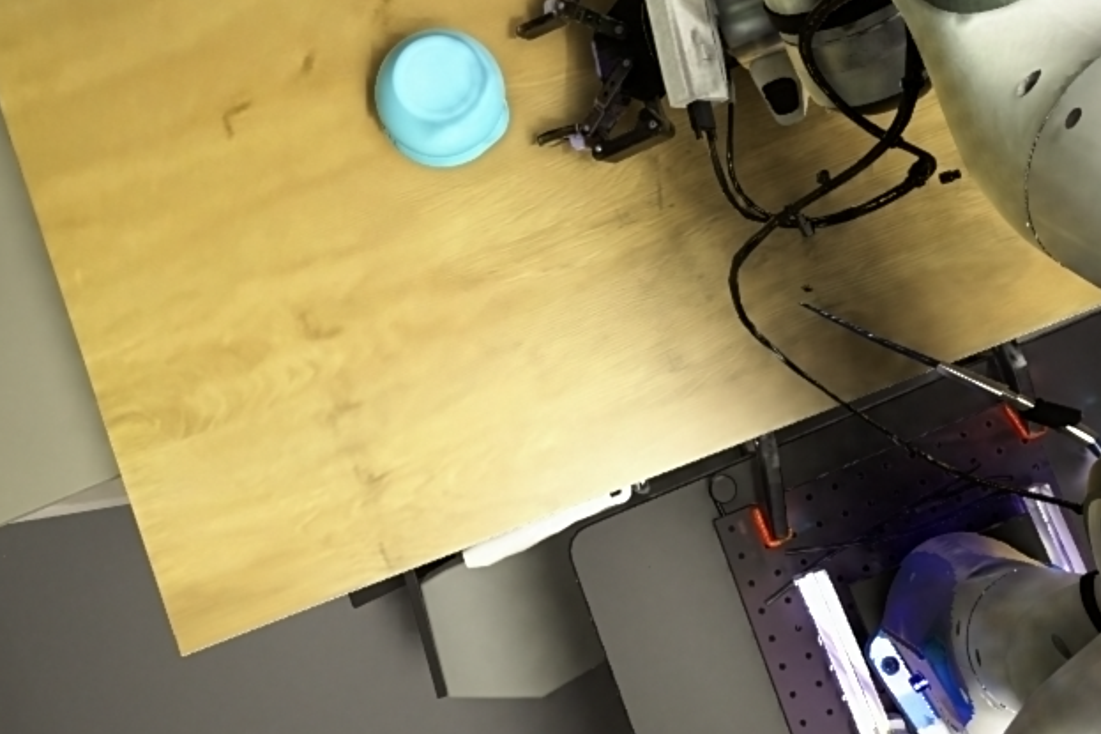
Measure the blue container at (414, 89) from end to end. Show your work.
Real size ≈ 11.2 cm
Edge pixels: (419, 32), (462, 162)
Size in the image = √((462 − 419)² + (162 − 32)²) = 137 px
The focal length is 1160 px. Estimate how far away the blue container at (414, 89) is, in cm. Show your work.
Depth = focal length × real size ÷ size in the image = 1160 × 11.2 ÷ 137 = 94.8 cm
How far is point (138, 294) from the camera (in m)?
0.924
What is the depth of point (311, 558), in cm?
89.7
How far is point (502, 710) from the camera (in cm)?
176.2
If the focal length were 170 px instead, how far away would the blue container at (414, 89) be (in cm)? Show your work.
Depth = focal length × real size ÷ size in the image = 170 × 11.2 ÷ 137 = 13.9 cm
